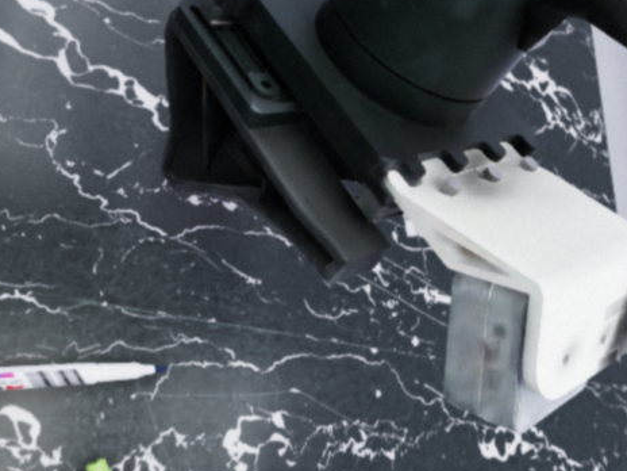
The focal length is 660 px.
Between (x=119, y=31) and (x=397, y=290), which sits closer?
(x=119, y=31)

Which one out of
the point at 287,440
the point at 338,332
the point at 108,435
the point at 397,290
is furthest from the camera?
the point at 397,290

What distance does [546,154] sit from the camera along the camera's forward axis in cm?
58.3

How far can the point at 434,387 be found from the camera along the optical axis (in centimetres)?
43.7

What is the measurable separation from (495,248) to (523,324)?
1.9 centimetres

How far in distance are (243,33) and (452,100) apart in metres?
0.072

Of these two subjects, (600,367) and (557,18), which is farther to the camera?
(600,367)

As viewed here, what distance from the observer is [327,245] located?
0.588ft

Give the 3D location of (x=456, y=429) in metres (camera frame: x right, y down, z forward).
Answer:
(0.094, 0.128, 0.438)

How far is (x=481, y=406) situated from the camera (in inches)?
6.71

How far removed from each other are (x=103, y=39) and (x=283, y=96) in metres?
0.210

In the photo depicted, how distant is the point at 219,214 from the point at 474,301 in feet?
0.775

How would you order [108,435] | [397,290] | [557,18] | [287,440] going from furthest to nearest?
1. [397,290]
2. [287,440]
3. [108,435]
4. [557,18]

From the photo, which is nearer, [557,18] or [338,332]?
[557,18]

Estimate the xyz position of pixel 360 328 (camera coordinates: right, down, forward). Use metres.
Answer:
(0.029, 0.058, 0.416)

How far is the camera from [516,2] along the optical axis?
0.163 meters

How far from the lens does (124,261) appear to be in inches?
13.42

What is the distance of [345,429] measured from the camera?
38.9 centimetres

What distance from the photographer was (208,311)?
1.181ft

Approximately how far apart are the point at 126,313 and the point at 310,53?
0.643ft

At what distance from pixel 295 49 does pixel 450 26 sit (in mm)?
43

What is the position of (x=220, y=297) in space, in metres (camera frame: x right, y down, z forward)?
(-0.051, 0.034, 0.367)

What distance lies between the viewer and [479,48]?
173 millimetres
